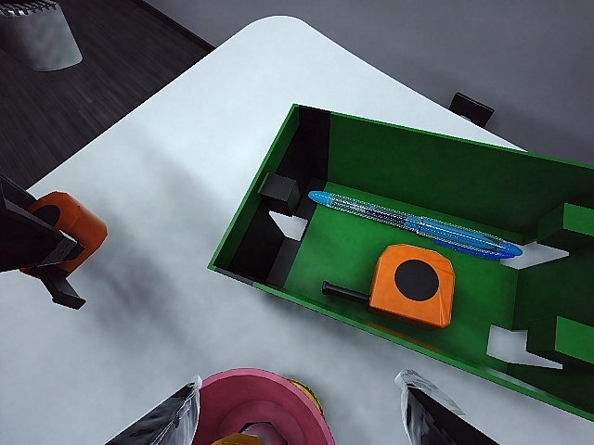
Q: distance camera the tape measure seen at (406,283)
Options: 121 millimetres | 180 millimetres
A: 180 millimetres
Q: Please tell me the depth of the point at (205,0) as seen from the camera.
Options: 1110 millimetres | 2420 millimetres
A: 1110 millimetres
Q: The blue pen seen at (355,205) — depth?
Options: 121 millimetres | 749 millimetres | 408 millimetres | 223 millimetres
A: 223 millimetres
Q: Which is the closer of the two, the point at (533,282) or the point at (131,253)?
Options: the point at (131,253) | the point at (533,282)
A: the point at (533,282)
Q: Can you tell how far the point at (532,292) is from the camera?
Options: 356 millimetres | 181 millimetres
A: 181 millimetres
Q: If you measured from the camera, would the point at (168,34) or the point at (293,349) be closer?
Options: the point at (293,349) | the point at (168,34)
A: the point at (293,349)
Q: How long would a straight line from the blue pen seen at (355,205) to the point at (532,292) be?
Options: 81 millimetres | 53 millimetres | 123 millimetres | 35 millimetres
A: 123 millimetres
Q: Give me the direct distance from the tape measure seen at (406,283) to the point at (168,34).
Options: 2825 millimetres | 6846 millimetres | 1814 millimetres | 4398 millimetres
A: 1814 millimetres
